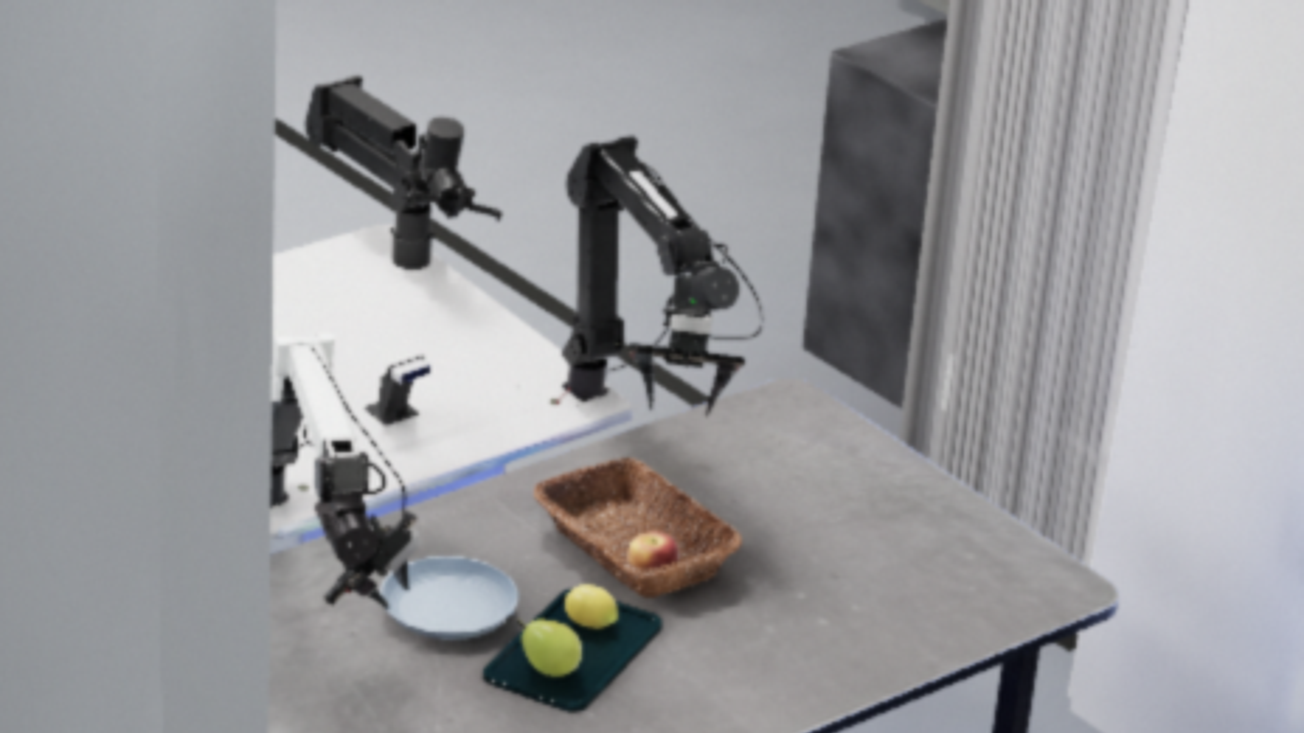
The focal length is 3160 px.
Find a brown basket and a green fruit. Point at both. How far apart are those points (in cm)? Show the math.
Brown basket: pixel (636, 506), depth ≈ 475.7 cm
Green fruit: pixel (546, 647), depth ≈ 433.9 cm
Offset in the image plane ≈ 22.7 cm
Depth offset = 475.7 − 433.9 = 41.8 cm
Total distance = √(offset in the image plane² + depth offset²) = √(22.7² + 41.8²) = 47.6 cm
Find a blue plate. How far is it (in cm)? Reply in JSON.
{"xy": [439, 593], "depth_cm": 454.5}
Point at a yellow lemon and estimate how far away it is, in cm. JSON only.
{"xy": [583, 599], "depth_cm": 445.6}
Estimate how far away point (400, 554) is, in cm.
425.0
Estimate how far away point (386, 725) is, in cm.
426.7
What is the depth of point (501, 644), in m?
4.448
